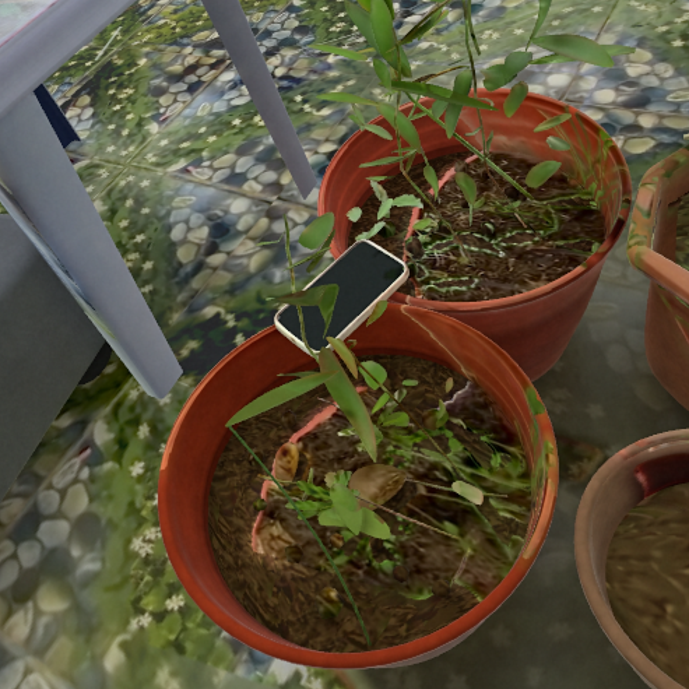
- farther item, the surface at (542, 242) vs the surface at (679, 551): the surface at (542, 242)
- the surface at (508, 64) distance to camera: 61.8 centimetres
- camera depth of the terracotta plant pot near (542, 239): 75.8 centimetres
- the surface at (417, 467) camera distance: 60.7 centimetres
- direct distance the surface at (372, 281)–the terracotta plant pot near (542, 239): 23.9 centimetres
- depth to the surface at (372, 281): 65.3 centimetres
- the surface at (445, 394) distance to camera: 65.4 centimetres
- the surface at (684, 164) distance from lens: 66.3 centimetres
